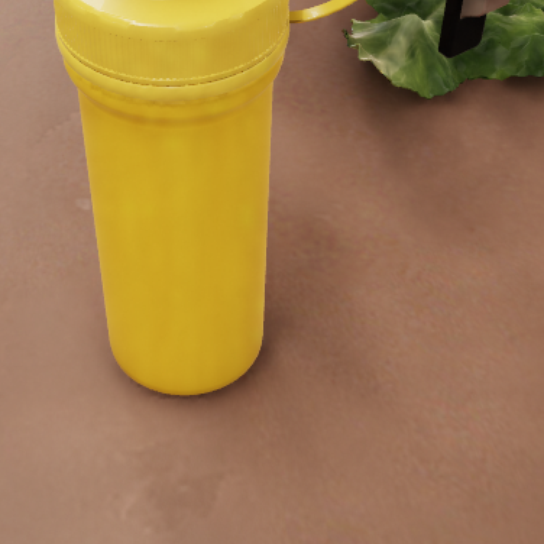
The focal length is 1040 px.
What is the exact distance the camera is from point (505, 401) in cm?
38.4

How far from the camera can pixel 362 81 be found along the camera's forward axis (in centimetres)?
51.4

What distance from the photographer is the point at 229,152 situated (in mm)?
300

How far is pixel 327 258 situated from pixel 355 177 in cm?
5.2

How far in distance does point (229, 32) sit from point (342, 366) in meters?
0.16

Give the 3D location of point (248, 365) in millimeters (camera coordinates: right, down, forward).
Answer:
(-9, 34, 385)

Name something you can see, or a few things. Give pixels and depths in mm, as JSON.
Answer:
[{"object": "yellow sauce bottle", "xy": [191, 277], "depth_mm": 332}]

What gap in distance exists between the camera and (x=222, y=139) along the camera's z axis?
0.968 ft

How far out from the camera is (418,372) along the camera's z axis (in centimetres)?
39.2

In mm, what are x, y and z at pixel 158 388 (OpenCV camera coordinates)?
(-41, 42, 377)

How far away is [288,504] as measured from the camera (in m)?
0.35

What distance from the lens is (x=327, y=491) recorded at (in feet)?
1.17

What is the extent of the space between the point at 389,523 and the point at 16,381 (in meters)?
0.14

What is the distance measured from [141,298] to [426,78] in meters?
0.22

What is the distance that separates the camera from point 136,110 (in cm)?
28.0
